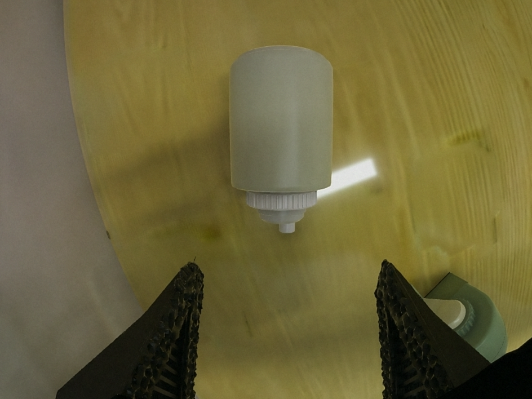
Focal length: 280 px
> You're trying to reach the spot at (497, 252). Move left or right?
right
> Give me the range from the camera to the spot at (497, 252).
8.3 inches
